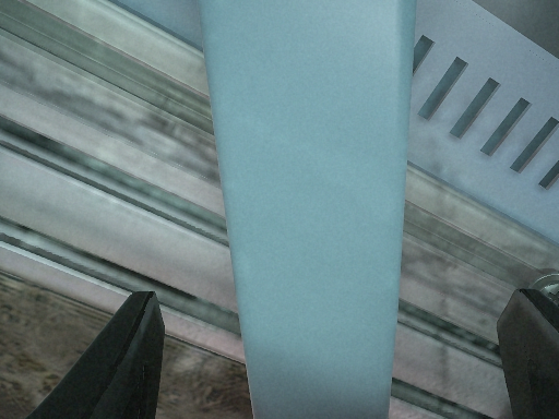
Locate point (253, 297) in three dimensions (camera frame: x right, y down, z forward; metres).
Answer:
(-0.005, 0.017, 0.094)

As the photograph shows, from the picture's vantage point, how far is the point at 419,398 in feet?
0.612

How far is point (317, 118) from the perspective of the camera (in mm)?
78

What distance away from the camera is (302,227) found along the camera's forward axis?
8.7cm

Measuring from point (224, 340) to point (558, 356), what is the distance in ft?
0.339

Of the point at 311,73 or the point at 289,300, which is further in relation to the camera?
the point at 289,300

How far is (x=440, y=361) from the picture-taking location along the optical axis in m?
0.168

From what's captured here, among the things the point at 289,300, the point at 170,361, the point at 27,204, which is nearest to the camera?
the point at 289,300

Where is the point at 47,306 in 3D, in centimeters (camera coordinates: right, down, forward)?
(-7.5, 3.1, 15.4)

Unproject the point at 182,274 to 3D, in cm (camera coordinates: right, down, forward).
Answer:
(-3.0, 2.0, 14.8)

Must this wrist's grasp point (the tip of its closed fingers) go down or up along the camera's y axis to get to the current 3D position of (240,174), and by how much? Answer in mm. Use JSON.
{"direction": "up", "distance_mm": 29}

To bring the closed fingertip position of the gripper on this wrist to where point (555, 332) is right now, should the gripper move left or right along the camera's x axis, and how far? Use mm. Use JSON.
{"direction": "right", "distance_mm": 39}

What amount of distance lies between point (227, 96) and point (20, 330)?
12.7 centimetres

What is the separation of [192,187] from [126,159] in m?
0.019

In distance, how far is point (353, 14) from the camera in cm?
7.1

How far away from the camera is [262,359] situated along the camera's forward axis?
0.337 ft

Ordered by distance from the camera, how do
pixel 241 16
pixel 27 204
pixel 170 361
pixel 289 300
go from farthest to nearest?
pixel 170 361 → pixel 27 204 → pixel 289 300 → pixel 241 16

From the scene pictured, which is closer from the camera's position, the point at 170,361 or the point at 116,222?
the point at 116,222

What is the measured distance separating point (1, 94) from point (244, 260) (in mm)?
82

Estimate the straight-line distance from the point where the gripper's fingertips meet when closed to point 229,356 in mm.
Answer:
71

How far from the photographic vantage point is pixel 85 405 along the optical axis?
7.2 cm

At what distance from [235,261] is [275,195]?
0.053 feet

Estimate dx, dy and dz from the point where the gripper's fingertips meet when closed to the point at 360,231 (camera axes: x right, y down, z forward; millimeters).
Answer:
(3, -19, -18)

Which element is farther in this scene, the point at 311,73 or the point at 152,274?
the point at 152,274

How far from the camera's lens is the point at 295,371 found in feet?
0.344

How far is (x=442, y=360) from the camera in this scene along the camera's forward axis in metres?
0.168
